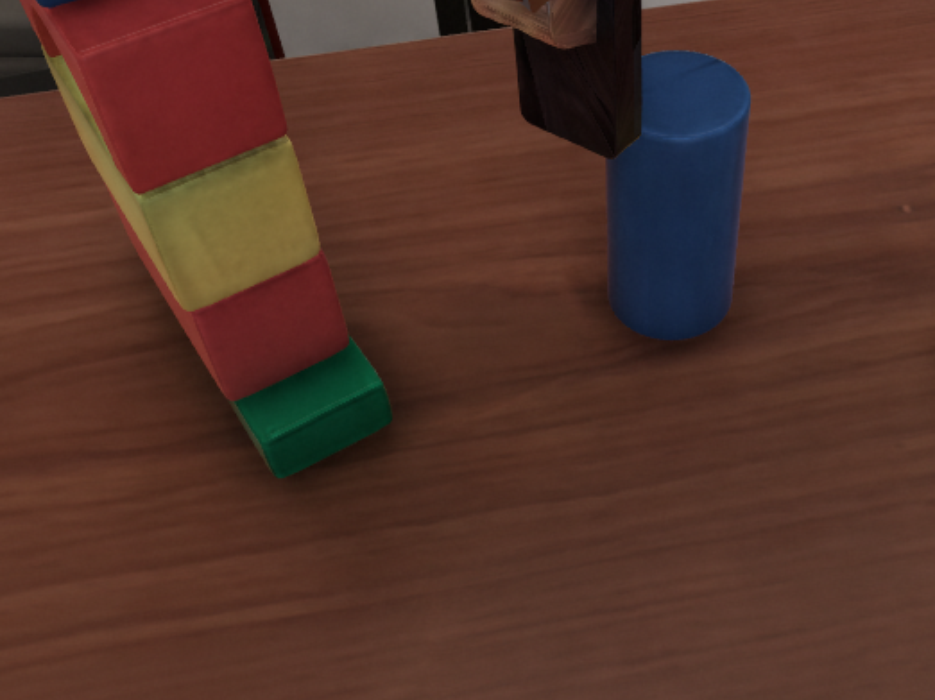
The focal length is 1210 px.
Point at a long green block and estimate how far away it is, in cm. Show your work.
Position in the image: (287, 430)
Edge pixels: (252, 441), (379, 376)
Size in the image = √((379 − 252)² + (441 − 376)²) = 143 px
Real size ≈ 2.9 cm
Distance from the camera = focal length × real size / size in the image = 1210 × 2.9 / 143 = 24.5 cm
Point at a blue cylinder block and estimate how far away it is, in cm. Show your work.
Position in the image: (647, 281)
Edge pixels: (658, 339), (686, 50)
Size in the image = √((686 − 658)² + (339 − 50)²) = 290 px
Real size ≈ 6.6 cm
Distance from the camera = focal length × real size / size in the image = 1210 × 6.6 / 290 = 27.5 cm
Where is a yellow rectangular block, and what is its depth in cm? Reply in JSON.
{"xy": [255, 235], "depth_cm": 22.7}
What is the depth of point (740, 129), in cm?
24.2
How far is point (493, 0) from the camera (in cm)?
17.9
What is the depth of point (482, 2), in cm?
18.0
